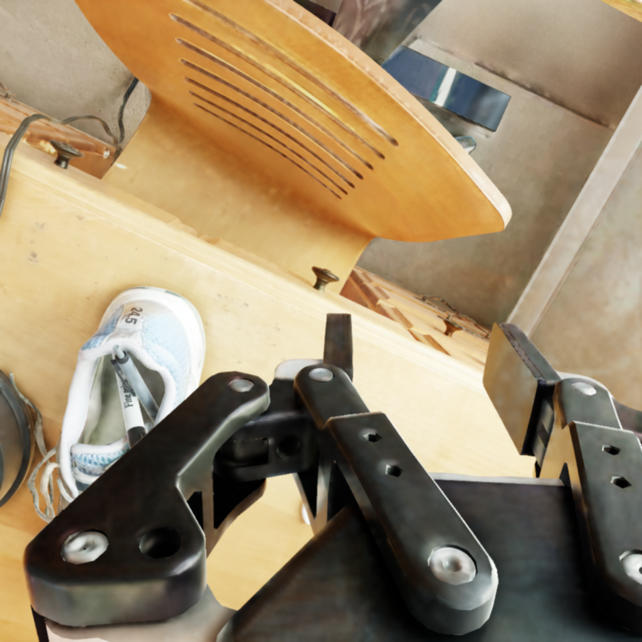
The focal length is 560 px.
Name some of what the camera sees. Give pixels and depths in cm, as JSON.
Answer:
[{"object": "pen", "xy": [127, 365], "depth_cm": 36.3}]

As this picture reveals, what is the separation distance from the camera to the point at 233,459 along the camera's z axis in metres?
0.120

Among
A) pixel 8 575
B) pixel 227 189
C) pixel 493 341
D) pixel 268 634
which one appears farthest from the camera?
pixel 227 189

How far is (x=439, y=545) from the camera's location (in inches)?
2.87

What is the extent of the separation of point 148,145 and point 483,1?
2.468 ft

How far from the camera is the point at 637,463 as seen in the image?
0.093 meters

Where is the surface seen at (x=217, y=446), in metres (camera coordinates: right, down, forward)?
(-0.019, 0.023, 0.103)

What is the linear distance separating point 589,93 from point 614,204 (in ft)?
0.831

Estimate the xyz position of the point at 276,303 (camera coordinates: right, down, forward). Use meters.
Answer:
(-0.037, -0.015, 0.469)

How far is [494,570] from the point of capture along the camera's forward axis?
0.230ft

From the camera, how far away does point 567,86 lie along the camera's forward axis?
3.781 feet

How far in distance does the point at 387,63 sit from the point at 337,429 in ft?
3.426

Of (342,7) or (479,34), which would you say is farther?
(479,34)

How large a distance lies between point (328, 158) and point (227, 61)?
13.6 centimetres

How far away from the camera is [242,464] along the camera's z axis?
0.392 ft

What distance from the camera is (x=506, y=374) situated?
0.501 ft

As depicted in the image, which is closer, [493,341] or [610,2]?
[493,341]

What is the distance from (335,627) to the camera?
69 mm
